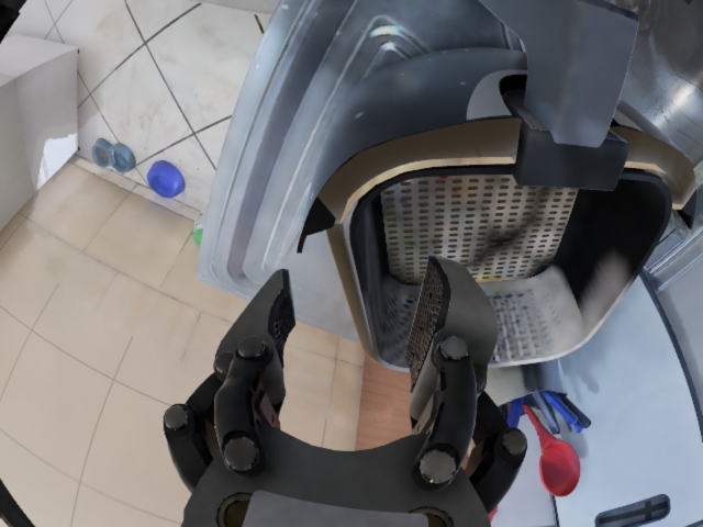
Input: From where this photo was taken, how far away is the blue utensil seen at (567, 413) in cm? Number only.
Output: 23.3
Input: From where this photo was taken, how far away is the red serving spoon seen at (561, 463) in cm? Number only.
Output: 25.9
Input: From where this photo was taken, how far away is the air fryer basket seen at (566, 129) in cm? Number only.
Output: 8.5
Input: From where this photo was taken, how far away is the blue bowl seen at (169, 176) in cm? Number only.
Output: 119.5
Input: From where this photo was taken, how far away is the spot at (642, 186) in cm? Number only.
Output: 13.6
